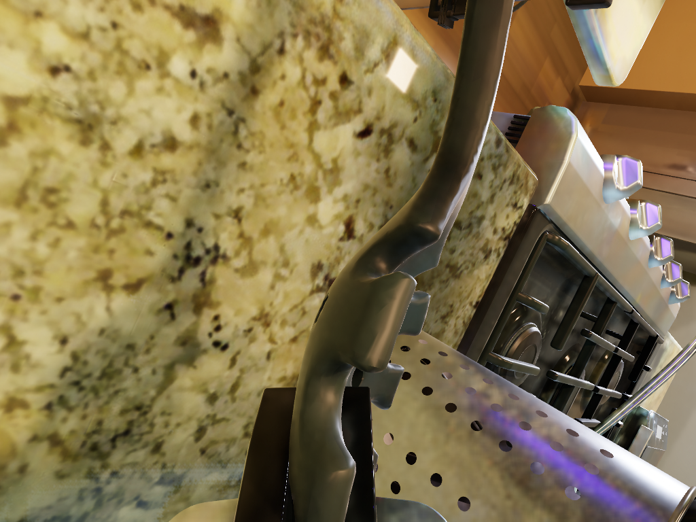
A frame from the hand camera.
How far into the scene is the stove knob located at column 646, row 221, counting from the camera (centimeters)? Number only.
53.0
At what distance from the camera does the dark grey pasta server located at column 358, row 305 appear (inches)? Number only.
2.8
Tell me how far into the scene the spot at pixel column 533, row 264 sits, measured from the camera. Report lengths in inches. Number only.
16.2
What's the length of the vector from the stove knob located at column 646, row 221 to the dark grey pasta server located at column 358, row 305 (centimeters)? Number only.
57.6
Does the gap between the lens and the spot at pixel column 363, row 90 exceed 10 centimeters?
Yes.
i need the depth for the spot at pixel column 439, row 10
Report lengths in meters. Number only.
0.427
